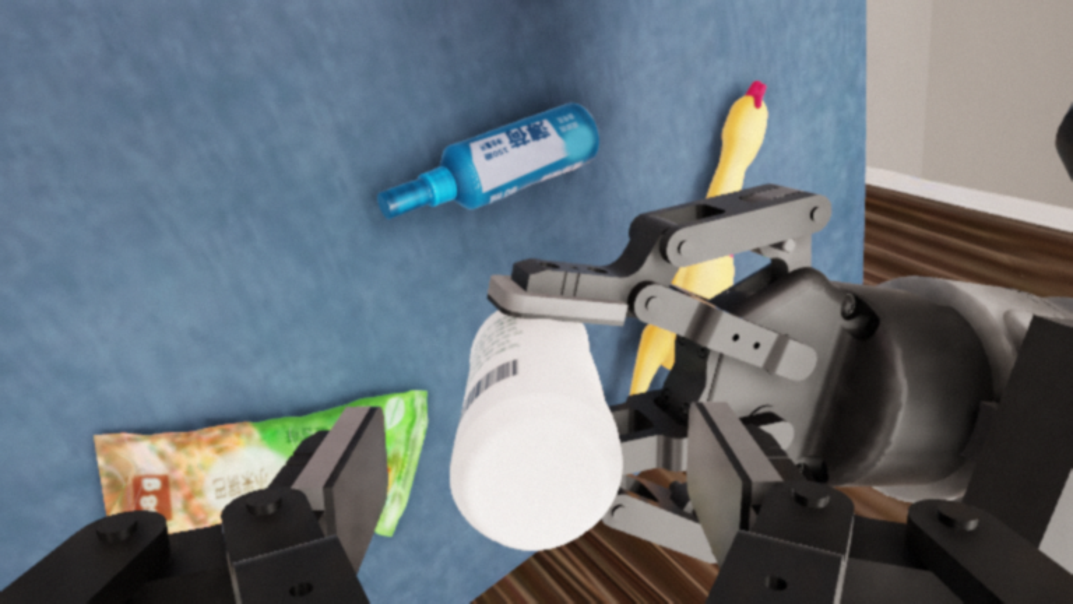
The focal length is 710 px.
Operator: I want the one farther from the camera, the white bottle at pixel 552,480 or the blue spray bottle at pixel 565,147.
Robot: the blue spray bottle
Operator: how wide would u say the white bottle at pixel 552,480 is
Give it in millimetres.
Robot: 35 millimetres
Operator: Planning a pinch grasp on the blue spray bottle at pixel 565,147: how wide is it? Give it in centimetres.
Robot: 4.3 centimetres
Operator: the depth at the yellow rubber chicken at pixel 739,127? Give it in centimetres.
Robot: 60.5 centimetres
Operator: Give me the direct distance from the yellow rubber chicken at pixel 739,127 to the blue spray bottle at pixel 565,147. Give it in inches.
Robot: 7.8 inches
